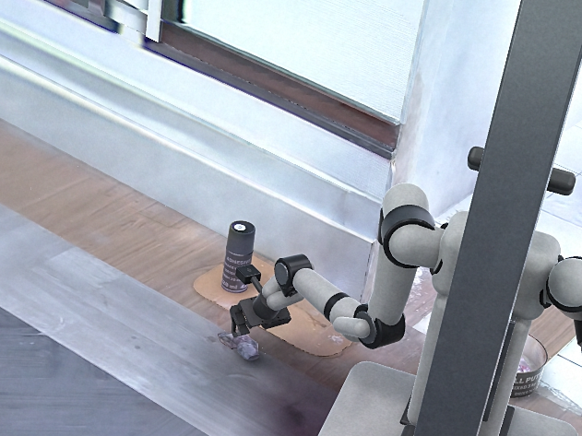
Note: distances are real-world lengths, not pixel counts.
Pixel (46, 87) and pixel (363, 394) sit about 4.7 ft from each other.
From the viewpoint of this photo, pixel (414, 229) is 7.2 ft away.
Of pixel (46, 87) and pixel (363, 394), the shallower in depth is pixel (363, 394).
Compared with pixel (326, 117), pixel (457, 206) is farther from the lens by 2.0 ft.
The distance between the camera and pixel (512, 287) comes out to 6.6 ft.
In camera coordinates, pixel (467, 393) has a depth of 6.9 ft.
